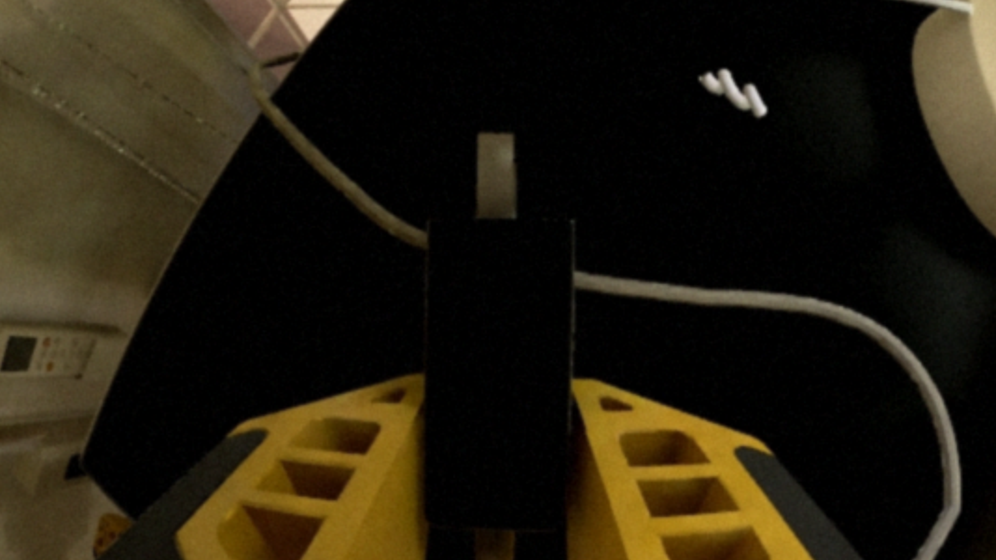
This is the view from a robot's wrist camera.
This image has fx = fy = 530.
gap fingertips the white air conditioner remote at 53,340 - 440 millimetres.
